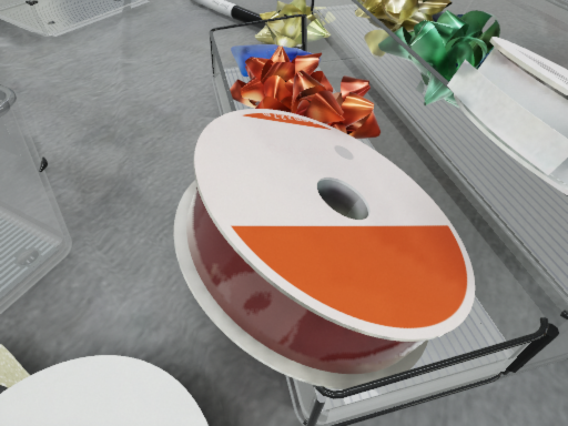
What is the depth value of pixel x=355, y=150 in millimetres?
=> about 153 mm
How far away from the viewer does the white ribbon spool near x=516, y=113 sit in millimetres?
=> about 99 mm
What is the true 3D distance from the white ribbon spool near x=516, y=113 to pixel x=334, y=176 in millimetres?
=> about 56 mm
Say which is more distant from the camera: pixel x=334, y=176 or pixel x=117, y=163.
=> pixel x=117, y=163
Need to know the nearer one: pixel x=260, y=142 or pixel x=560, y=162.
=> pixel x=560, y=162
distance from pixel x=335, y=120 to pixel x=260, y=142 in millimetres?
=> about 47 mm
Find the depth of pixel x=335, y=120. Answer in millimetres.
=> about 157 mm
